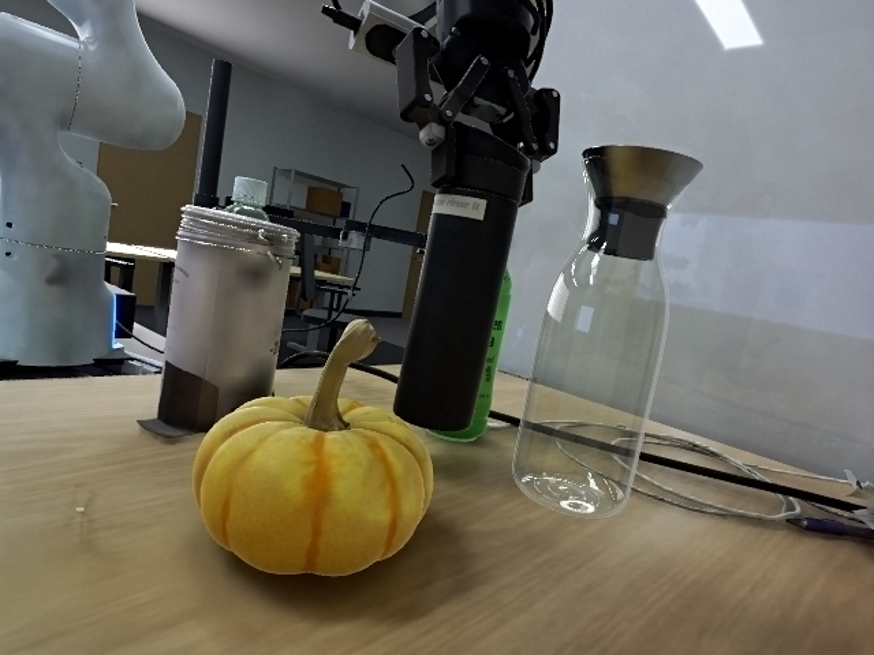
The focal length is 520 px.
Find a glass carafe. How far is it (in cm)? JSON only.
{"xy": [579, 322], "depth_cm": 35.5}
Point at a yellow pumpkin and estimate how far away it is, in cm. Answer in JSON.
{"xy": [292, 463], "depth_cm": 23.3}
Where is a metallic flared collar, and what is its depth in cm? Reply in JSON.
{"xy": [657, 161], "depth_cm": 33.7}
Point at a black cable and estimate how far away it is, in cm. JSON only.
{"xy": [679, 467], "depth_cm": 50.3}
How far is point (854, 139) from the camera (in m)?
0.61
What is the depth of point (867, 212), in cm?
59.7
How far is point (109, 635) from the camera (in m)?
0.20
